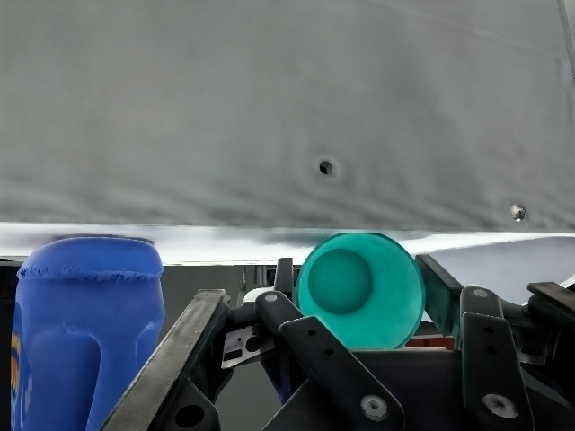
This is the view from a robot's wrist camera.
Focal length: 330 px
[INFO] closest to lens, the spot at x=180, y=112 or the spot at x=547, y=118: spot at x=180, y=112
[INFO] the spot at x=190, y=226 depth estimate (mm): 99
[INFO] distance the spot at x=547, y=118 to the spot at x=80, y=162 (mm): 187
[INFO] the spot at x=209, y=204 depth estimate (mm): 101
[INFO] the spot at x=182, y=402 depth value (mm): 74
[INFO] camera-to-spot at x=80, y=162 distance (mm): 93
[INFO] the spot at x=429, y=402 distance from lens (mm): 76
